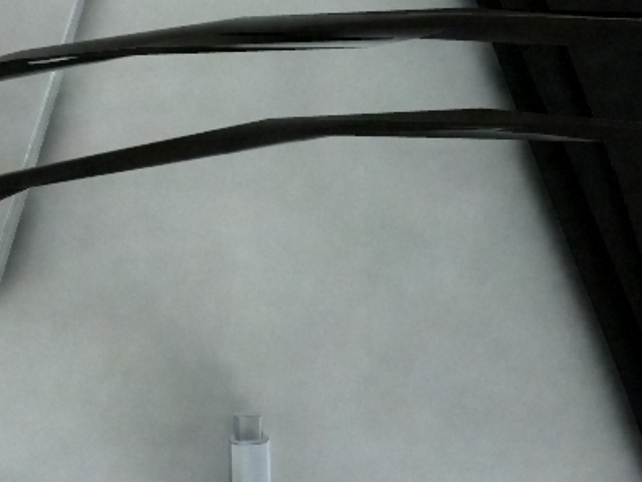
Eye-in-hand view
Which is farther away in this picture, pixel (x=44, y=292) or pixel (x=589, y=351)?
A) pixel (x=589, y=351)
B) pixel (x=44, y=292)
A
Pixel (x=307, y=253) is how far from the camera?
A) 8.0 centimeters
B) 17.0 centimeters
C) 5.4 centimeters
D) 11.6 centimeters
B
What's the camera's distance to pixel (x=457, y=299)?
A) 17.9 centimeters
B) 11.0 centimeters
A
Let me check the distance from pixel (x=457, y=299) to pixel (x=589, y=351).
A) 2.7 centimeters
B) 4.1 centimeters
B
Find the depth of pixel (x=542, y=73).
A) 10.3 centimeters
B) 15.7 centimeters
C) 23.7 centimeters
B
